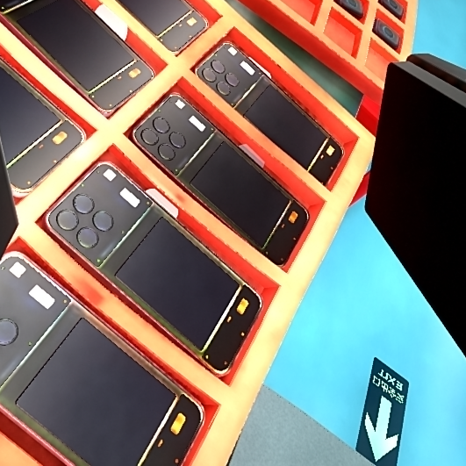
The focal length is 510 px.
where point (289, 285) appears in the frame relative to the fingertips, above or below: below
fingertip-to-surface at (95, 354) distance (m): 0.244
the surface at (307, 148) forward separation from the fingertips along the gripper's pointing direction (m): 0.370
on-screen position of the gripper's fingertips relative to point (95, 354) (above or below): above
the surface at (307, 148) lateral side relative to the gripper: right
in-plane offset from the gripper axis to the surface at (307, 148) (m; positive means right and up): 0.129, -0.150
